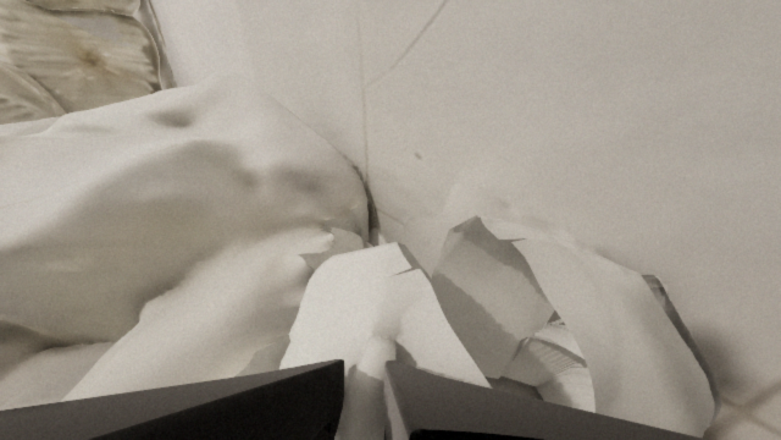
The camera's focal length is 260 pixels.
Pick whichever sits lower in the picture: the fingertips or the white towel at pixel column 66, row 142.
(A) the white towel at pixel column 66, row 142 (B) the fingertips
B
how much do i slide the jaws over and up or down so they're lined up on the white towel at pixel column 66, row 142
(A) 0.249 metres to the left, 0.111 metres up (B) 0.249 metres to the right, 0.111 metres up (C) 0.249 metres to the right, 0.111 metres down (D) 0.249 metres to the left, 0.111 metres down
A
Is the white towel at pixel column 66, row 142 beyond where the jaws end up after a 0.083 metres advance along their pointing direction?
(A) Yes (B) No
A
